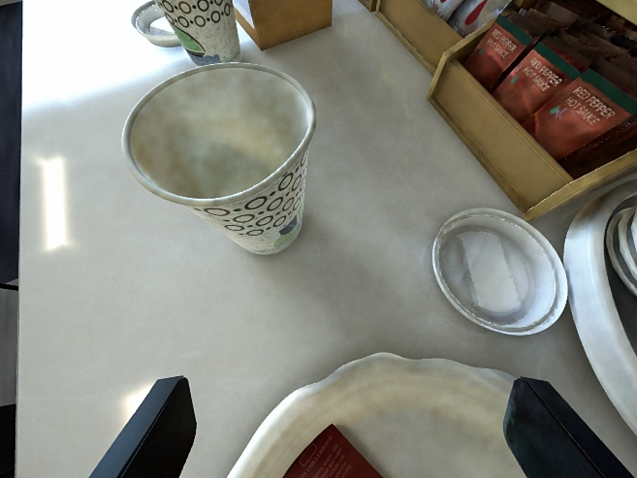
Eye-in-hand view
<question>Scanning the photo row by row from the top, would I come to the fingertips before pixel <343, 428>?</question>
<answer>yes</answer>
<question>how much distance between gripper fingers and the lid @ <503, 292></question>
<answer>166 mm</answer>
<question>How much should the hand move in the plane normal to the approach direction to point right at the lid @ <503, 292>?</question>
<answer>right by 124 mm, down by 41 mm</answer>
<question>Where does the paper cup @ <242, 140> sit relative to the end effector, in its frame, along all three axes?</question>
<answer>left by 65 mm, up by 67 mm, forward by 123 mm</answer>
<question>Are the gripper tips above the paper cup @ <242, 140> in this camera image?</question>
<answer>no</answer>
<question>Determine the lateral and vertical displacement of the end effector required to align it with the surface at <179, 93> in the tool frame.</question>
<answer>left by 86 mm, up by 92 mm</answer>
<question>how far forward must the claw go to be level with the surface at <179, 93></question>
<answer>86 mm</answer>
